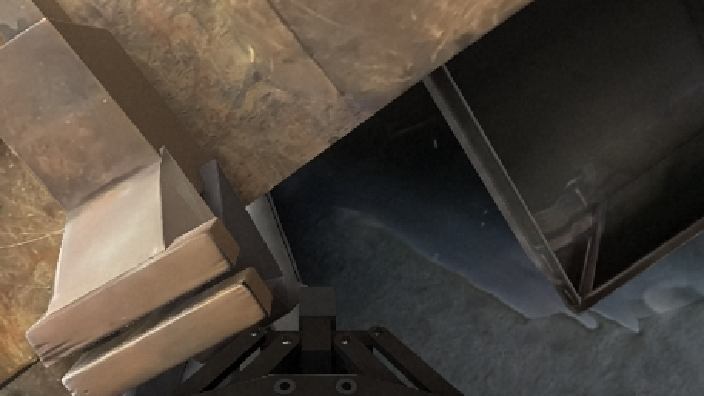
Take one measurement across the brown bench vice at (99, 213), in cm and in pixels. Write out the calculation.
Real size ≈ 16.8 cm
Opposite edges: (7, 42), (152, 311)
Size in the image = √((152 - 7)² + (311 - 42)²) = 306 px
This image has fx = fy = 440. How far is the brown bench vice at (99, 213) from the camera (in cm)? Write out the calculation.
Distance from the camera = focal length × real size / size in the image = 440 × 16.8 / 306 = 24.2 cm
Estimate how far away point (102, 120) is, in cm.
25.3
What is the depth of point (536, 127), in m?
0.514
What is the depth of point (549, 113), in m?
0.511
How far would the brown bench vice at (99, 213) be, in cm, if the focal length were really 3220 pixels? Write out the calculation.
Distance from the camera = focal length × real size / size in the image = 3220 × 16.8 / 306 = 176.8 cm
